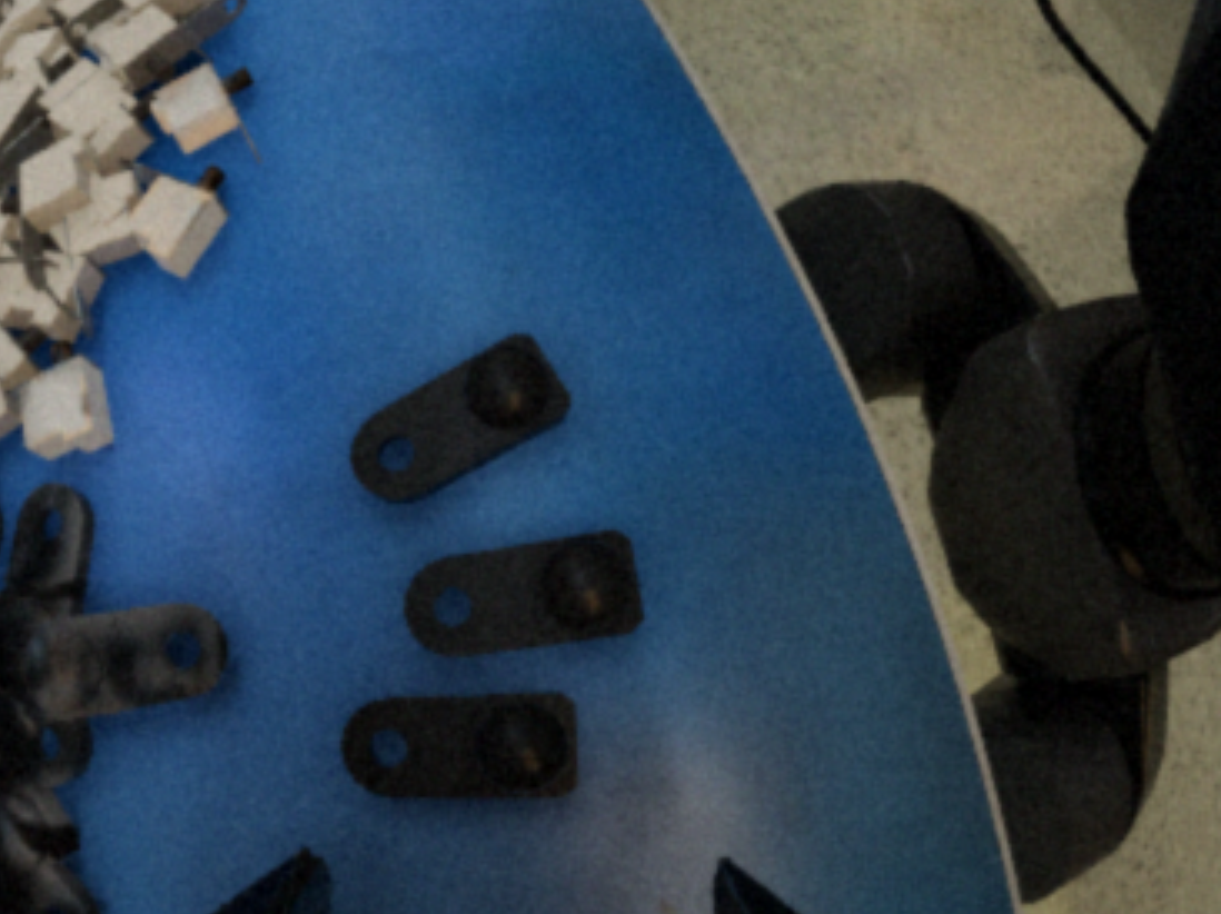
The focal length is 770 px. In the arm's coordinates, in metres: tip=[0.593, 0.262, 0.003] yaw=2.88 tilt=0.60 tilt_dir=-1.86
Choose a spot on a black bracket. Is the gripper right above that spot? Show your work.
Black bracket: at (492, 728)
Spot straight below the gripper: (519, 827)
Offset right in the image ≈ -0.005 m
Offset up in the image ≈ 0.020 m
Image right, in the arm's axes = (cos(yaw), sin(yaw)) = (cos(2.88), sin(2.88)) = (-0.966, 0.259)
Image up, in the arm's axes = (-sin(yaw), cos(yaw)) = (-0.259, -0.966)
Move = offset right × image right + offset up × image up = -0.005 × (-0.966, 0.259) + 0.020 × (-0.259, -0.966) = (0.000, -0.021) m
Target = tip + move = (0.593, 0.262) + (0.000, -0.021) = (0.593, 0.241) m
Length of the move = √(0.000² + (-0.021)²) = 0.021 m
Lined up (within 0.02 m)? 0.021 ≥ 0.02, so no
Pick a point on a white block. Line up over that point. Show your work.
White block: at (71, 401)
Spot straight below the gripper: (519, 827)
Offset right in the image ≈ -0.096 m
Offset up in the image ≈ 0.082 m
Image right, in the arm's axes = (cos(yaw), sin(yaw)) = (cos(2.88), sin(2.88)) = (-0.966, 0.259)
Image up, in the arm's axes = (-sin(yaw), cos(yaw)) = (-0.259, -0.966)
Move = offset right × image right + offset up × image up = -0.096 × (-0.966, 0.259) + 0.082 × (-0.259, -0.966) = (0.071, -0.104) m
Target = tip + move = (0.593, 0.262) + (0.071, -0.104) = (0.664, 0.158) m
Length of the move = √(0.071² + (-0.104)²) = 0.126 m
Already lined up (within 0.02 m)? 0.126 ≥ 0.02, so no
